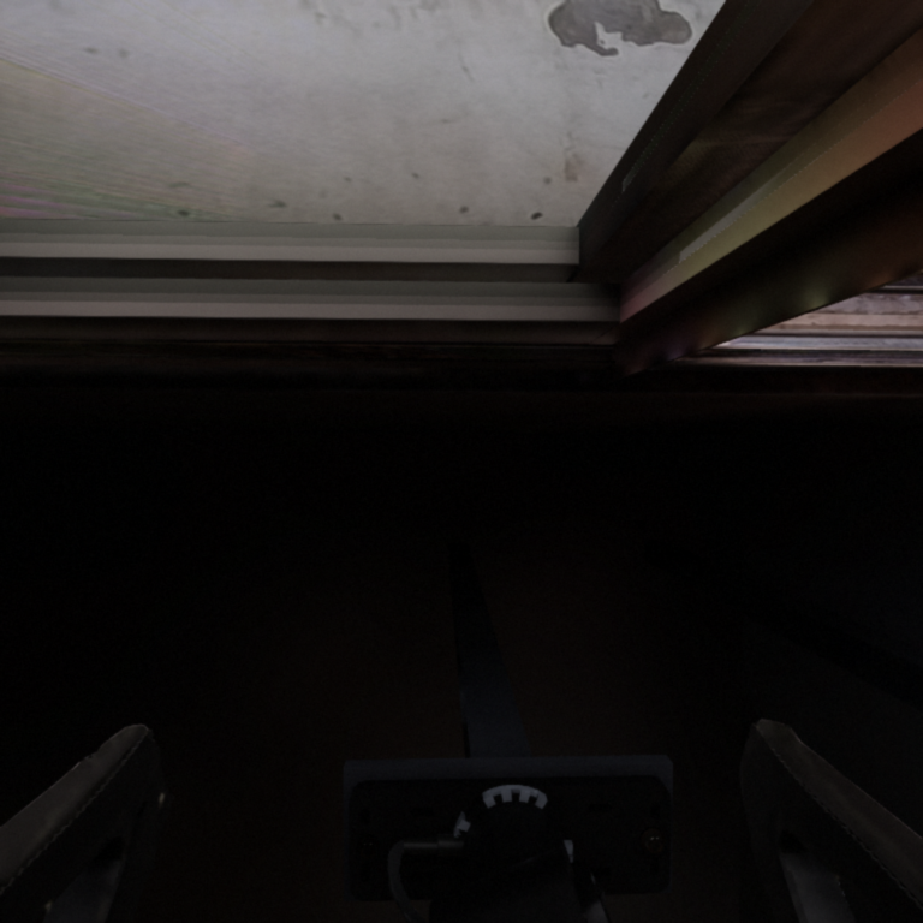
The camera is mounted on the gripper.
The distance from the gripper fingertips to the point at column 399, row 345 is what? I need it in mm. Reply in plain English. From the end effector fingertips to the point at column 399, row 345 it is 257 mm.
Is the point at column 889, row 280 on the left or right of the gripper as seen in the photo? Reply in plain English. The point at column 889, row 280 lies to the gripper's right.
In the direction the gripper is pointing, how far off is the point at column 905, row 355? I need it in mm. Reply in plain English. Ignoring sideways offset, the point at column 905, row 355 is ahead of the fingertips along the gripper's axis by 266 mm.
In the camera's picture, would you move the gripper up or down to point at the point at column 889, row 280? Reply in plain English. To aim directly at the point at column 889, row 280, the end effector must shift, in its own camera frame, up.
how far is the point at column 889, row 280 in front of gripper along the direction its pointing
I need it in mm. Reply in plain English. Moving straight along its axis, the tool tip reaches the level of the point at column 889, row 280 after 71 mm.
distance left right from fingers to the point at column 905, row 355? I need it in mm. Reply in plain English. Relative to the jaws, the side-to-side position of the point at column 905, row 355 is 254 mm right.
